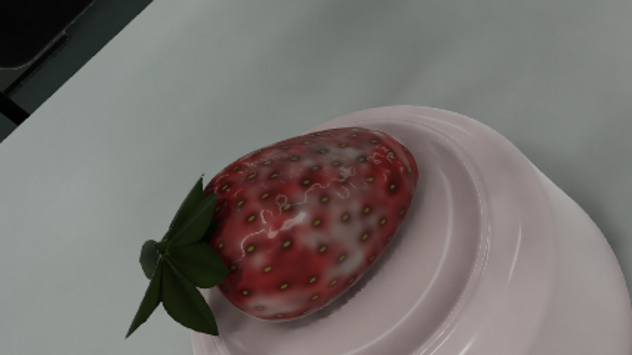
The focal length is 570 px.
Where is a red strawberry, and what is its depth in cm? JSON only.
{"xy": [293, 216], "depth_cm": 12.1}
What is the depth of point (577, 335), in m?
0.122
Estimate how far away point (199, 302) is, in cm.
12.1
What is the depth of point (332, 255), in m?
0.124
